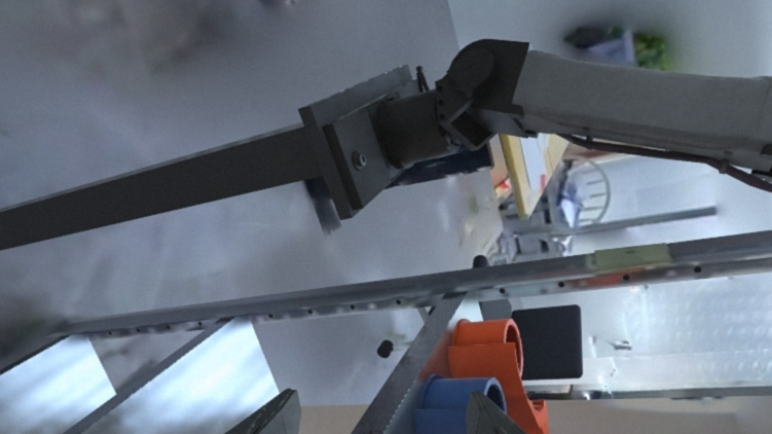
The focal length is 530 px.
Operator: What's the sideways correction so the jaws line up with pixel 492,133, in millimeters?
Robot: 81 mm right
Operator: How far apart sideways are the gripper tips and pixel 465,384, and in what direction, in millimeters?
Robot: 52 mm right
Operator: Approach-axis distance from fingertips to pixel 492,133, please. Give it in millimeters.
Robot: 377 mm
